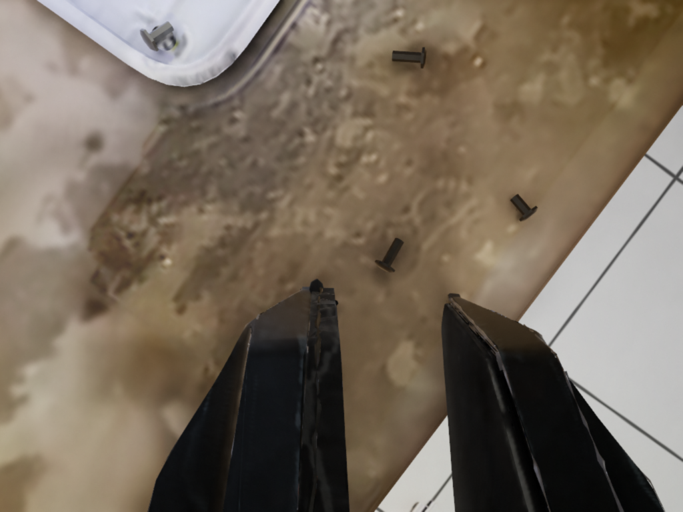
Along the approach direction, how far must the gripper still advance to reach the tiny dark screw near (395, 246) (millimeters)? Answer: 30 millimeters.
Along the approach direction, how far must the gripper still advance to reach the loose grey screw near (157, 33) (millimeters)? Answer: 38 millimeters.
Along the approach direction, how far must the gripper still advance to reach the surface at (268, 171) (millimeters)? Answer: 39 millimeters.
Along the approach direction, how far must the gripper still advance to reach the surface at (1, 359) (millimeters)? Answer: 21 millimeters.
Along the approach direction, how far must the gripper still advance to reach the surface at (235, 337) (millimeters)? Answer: 24 millimeters.
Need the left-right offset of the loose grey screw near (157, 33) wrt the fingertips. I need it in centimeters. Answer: Left by 4.0 centimeters.
